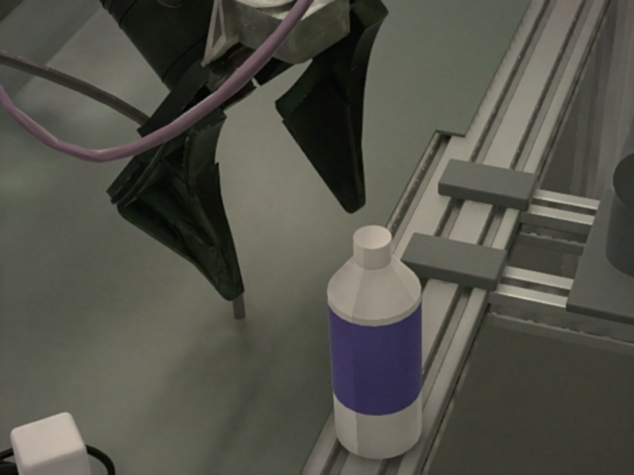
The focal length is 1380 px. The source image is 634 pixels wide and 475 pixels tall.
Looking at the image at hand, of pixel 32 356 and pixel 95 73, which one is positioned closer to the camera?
pixel 32 356

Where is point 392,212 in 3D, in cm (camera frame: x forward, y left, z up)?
(95.4, -5.2, 1.7)

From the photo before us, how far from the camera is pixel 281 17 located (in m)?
0.621

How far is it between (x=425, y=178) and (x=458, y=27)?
201 millimetres

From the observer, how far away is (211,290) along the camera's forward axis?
893 millimetres

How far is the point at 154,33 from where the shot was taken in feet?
2.302

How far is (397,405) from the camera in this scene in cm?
75.5

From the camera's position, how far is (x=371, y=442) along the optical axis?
0.771 m

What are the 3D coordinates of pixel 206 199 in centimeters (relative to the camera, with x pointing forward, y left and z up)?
(68.6, 5.5, 1.9)

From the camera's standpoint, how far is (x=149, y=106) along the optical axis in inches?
42.00

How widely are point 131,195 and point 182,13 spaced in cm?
9.6

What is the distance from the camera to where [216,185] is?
68.8cm

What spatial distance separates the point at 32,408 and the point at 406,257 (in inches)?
10.15

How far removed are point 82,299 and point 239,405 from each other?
144 millimetres

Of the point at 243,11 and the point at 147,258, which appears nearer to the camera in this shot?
the point at 243,11

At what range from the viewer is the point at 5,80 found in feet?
3.614

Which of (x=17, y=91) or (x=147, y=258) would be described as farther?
(x=17, y=91)

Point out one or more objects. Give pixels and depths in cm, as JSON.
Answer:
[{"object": "white bottle", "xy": [381, 290], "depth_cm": 71.4}, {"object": "grey cable", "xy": [88, 91], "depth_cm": 76.3}]
